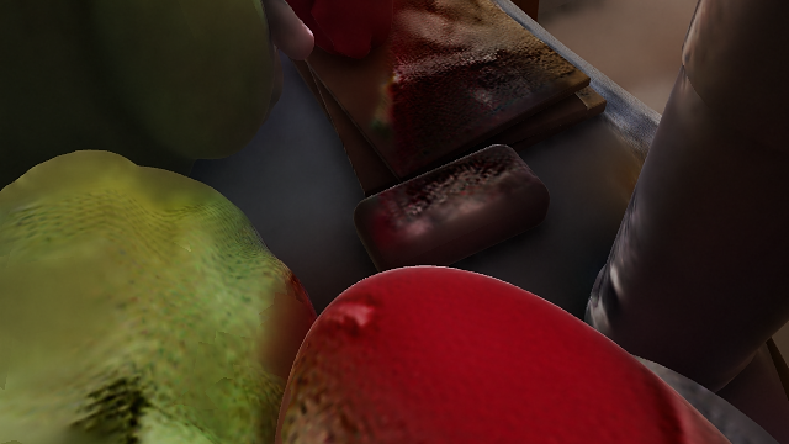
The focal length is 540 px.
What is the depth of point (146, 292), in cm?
13.3
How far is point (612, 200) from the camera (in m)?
0.28
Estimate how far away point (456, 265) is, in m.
0.26
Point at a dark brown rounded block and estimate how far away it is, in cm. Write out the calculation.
Pixel: (395, 236)
Edge pixels: (366, 249), (537, 176)
Span in pixels = √((537 - 366)² + (249 - 176)²) = 186 px
Actual span ≈ 8.7 cm
Depth = focal length · actual span / span in pixels = 540 · 8.7 / 186 = 25.3 cm
